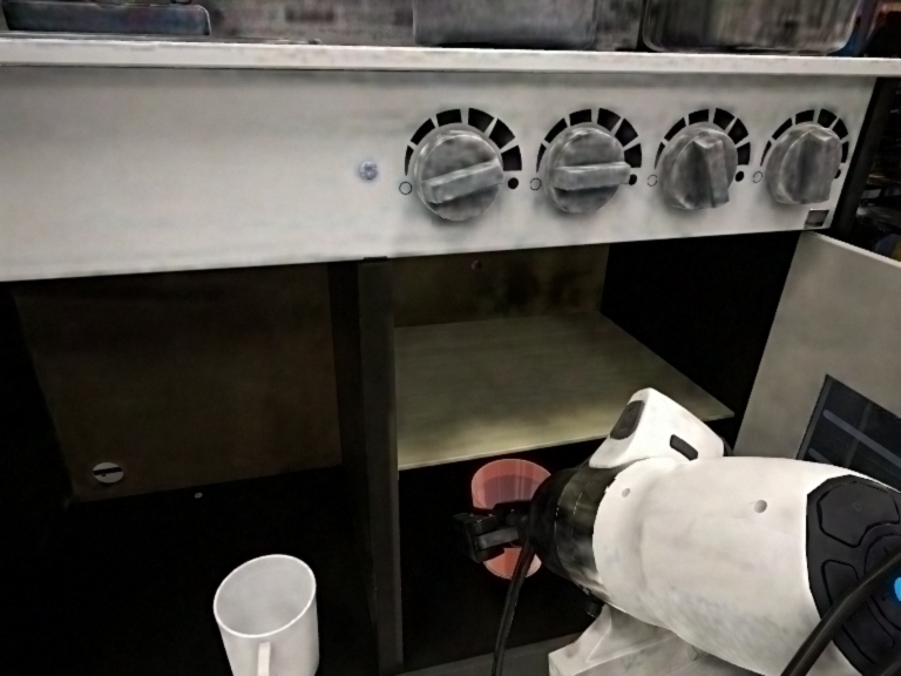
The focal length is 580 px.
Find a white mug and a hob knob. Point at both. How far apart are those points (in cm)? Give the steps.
White mug: pixel (249, 606), depth ≈ 45.8 cm
Hob knob: pixel (803, 155), depth ≈ 33.3 cm
Gap across the image ≈ 48.3 cm
Depth gap = 45.8 - 33.3 = 12.5 cm
Distance = √(gap across the image² + depth gap²) = √(48.3² + 12.5²) = 49.9 cm
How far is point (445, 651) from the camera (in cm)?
47.3
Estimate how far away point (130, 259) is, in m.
0.276
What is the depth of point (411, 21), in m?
0.497
